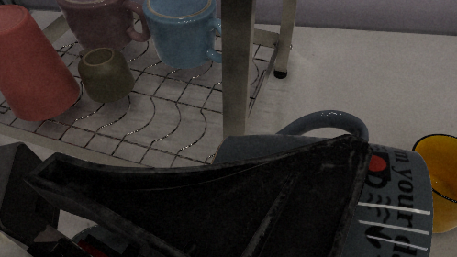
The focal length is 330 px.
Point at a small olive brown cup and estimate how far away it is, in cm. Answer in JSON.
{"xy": [105, 66], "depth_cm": 43.4}
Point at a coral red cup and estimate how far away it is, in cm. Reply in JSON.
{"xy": [24, 43], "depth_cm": 37.6}
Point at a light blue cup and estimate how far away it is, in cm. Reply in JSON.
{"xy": [195, 27], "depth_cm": 45.7}
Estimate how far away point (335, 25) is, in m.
0.722
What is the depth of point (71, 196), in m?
0.104
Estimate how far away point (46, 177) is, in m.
0.114
